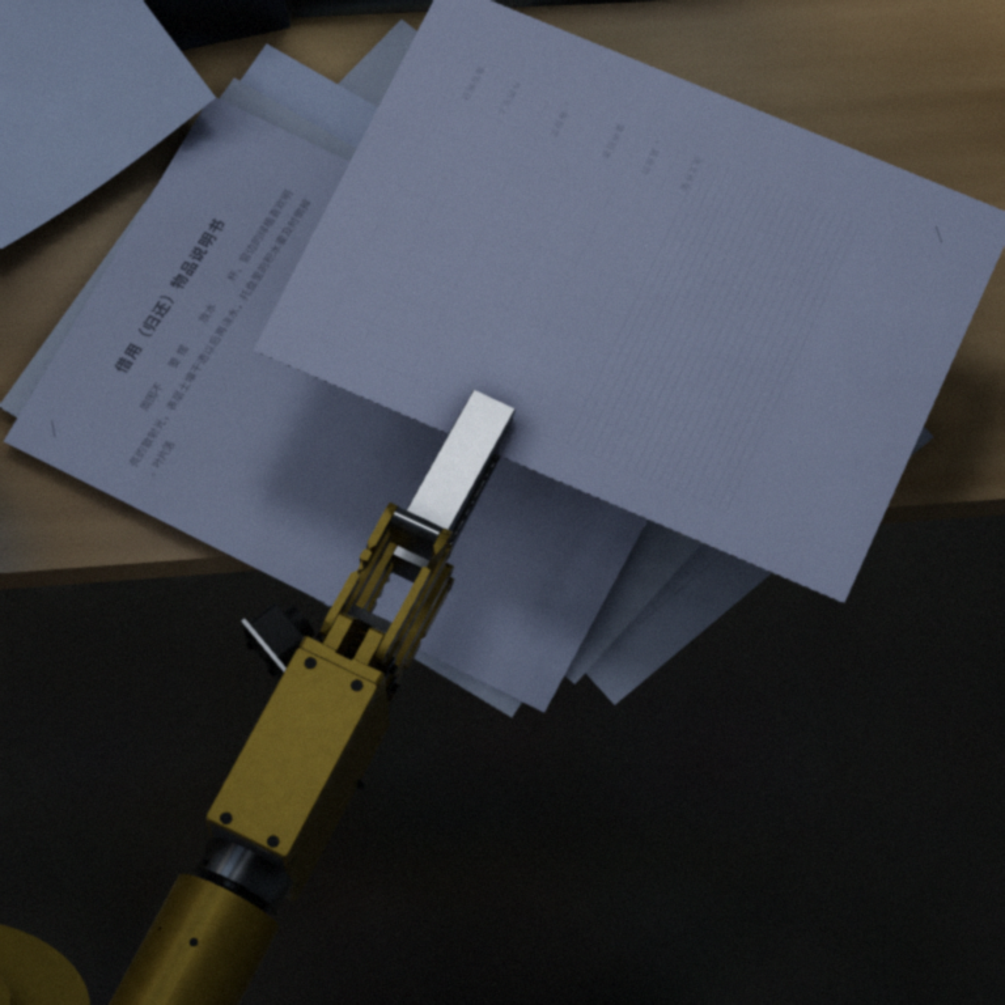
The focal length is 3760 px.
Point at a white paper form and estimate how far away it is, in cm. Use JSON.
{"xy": [699, 593], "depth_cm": 182.5}
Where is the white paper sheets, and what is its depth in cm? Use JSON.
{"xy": [18, 395], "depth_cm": 184.7}
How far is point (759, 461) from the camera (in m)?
1.73
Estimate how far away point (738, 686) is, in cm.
257.2
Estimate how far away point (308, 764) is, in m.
1.64
